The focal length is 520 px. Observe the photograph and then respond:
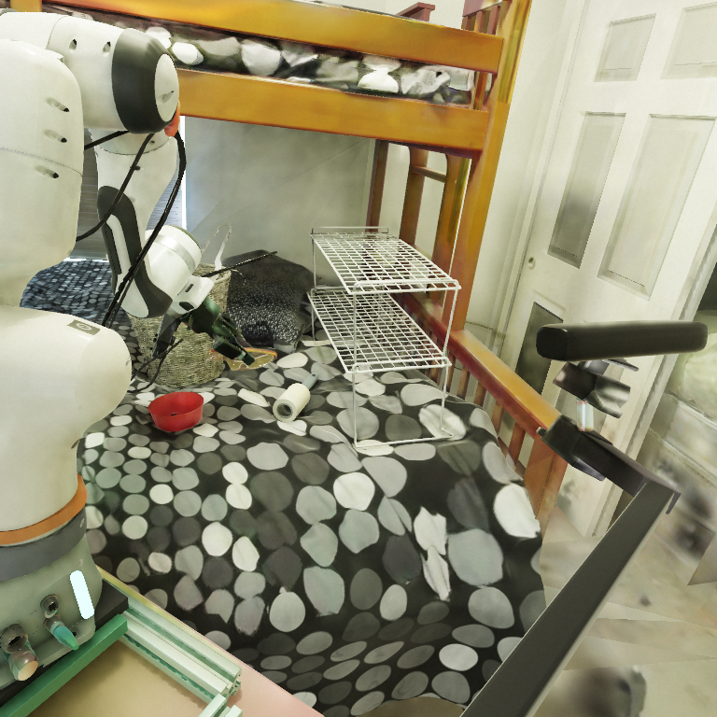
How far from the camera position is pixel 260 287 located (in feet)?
5.518

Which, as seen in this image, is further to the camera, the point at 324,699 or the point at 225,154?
the point at 225,154

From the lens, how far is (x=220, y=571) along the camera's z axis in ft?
3.180

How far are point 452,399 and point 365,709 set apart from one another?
767 millimetres

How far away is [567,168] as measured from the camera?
7.400 feet

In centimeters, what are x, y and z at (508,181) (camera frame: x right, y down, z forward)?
(72.7, -85.8, 254.0)

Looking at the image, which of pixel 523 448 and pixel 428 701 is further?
pixel 523 448

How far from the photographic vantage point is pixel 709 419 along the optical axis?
1.850 m

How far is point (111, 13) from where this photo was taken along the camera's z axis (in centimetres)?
104.9

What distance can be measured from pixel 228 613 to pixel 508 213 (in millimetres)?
2264

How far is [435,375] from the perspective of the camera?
65.70 inches

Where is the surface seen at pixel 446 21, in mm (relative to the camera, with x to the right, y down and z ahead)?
(366, -1396, 2173)

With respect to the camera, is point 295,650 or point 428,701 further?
point 428,701

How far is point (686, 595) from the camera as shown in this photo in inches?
75.86

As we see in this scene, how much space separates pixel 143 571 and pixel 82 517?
37.4 centimetres

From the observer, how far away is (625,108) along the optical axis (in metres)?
1.935

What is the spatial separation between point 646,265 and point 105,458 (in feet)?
5.884
